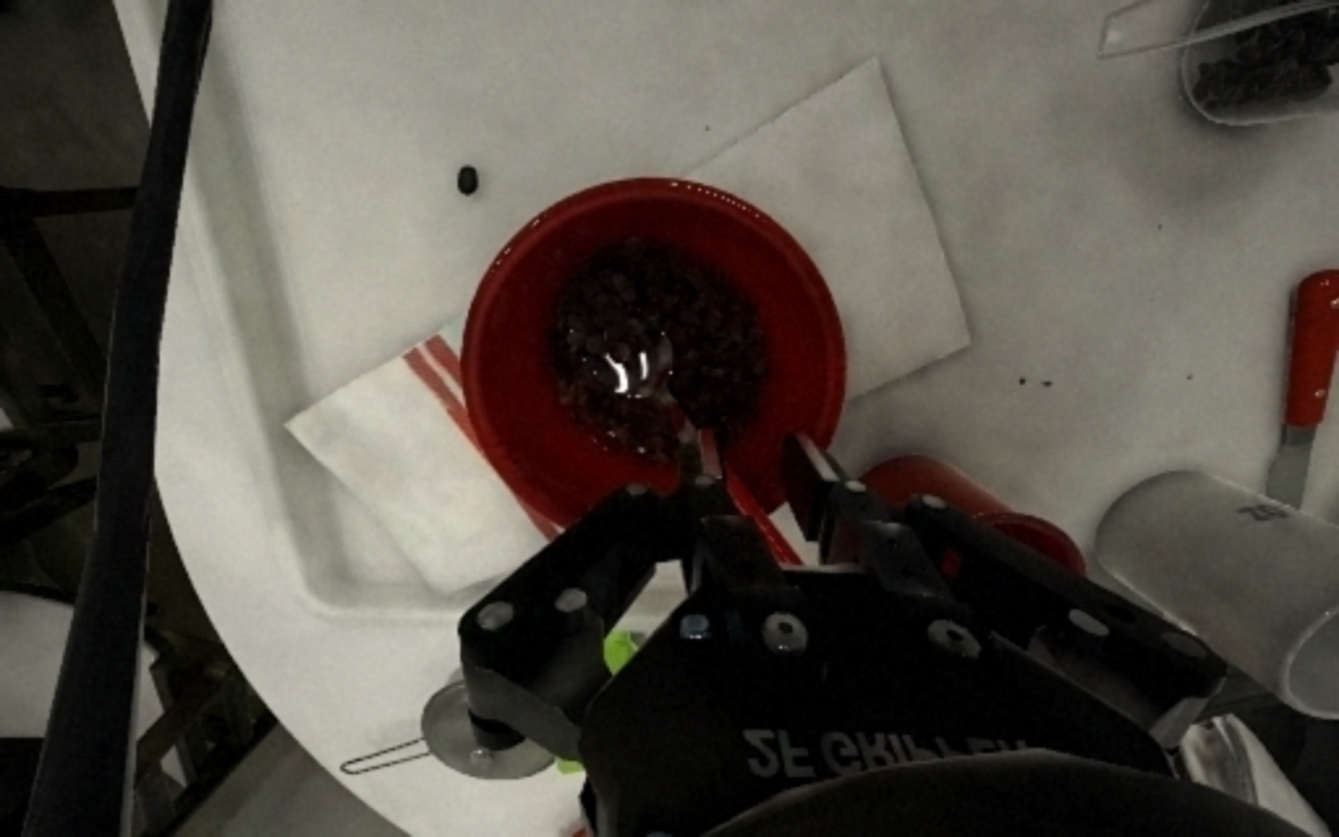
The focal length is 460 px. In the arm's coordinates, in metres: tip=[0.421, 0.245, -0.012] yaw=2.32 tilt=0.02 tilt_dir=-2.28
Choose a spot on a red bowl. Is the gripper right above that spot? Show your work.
Red bowl: pixel (662, 210)
Going straight down, the gripper lands at: (723, 393)
Offset right in the image ≈ -0.036 m
Offset up in the image ≈ 0.085 m
Image right, in the arm's axes = (cos(yaw), sin(yaw)) = (cos(2.32), sin(2.32)) = (-0.681, 0.732)
Image up, in the arm's axes = (-sin(yaw), cos(yaw)) = (-0.732, -0.681)
Move = offset right × image right + offset up × image up = -0.036 × (-0.681, 0.732) + 0.085 × (-0.732, -0.681) = (-0.038, -0.084) m
Target = tip + move = (0.421, 0.245) + (-0.038, -0.084) = (0.383, 0.161) m
Distance to move = √((-0.038)² + (-0.084)²) = 0.092 m
Lined up (within 0.02 m)? 0.092 ≥ 0.02, so no
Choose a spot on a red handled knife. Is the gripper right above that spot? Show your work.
Red handled knife: pixel (1319, 312)
Going straight down, the gripper lands at: (723, 393)
Offset right in the image ≈ 0.299 m
Offset up in the image ≈ 0.058 m
Image right, in the arm's axes = (cos(yaw), sin(yaw)) = (cos(2.32), sin(2.32)) = (-0.681, 0.732)
Image up, in the arm's axes = (-sin(yaw), cos(yaw)) = (-0.732, -0.681)
Move = offset right × image right + offset up × image up = 0.299 × (-0.681, 0.732) + 0.058 × (-0.732, -0.681) = (-0.246, 0.179) m
Target = tip + move = (0.421, 0.245) + (-0.246, 0.179) = (0.175, 0.424) m
Distance to move = √((-0.246)² + 0.179²) = 0.304 m
Lined up (within 0.02 m)? 0.304 ≥ 0.02, so no
